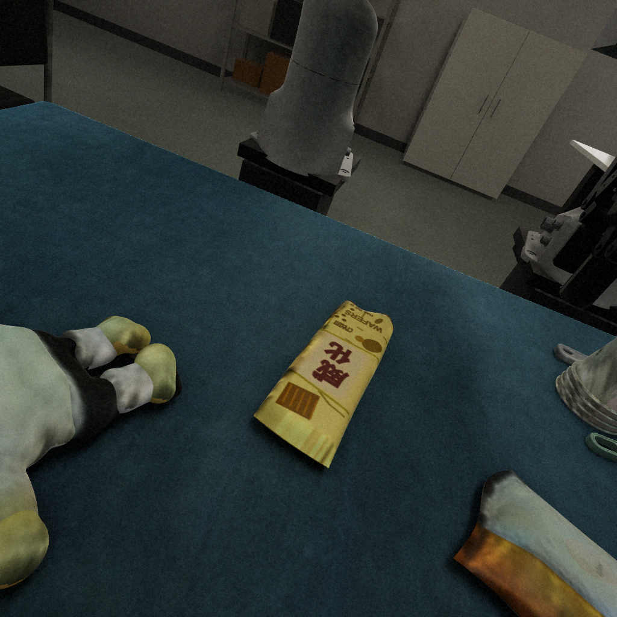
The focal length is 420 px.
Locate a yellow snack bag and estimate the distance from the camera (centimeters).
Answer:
(340, 373), 32.5 centimeters

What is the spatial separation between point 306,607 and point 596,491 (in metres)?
0.272

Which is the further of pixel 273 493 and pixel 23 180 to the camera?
pixel 23 180

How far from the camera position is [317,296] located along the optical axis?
43.9cm

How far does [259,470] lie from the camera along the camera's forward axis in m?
0.268

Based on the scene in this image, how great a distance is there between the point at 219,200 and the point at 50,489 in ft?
1.284

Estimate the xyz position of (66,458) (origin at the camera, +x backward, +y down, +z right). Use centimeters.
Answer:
(-23.7, 8.5, -13.7)

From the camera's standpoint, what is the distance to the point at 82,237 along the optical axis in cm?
39.2

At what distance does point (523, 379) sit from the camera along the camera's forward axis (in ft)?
1.443

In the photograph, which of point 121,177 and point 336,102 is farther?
point 336,102

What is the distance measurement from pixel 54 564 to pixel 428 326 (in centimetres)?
37.8

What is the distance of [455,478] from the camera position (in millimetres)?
311

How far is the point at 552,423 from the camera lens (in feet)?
1.305

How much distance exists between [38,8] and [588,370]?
136.4 centimetres

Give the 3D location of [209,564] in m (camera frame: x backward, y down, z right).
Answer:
(-0.218, 0.134, -0.051)

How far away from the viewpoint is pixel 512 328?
0.517 m

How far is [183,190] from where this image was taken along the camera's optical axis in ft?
1.731

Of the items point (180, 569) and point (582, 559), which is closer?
point (180, 569)
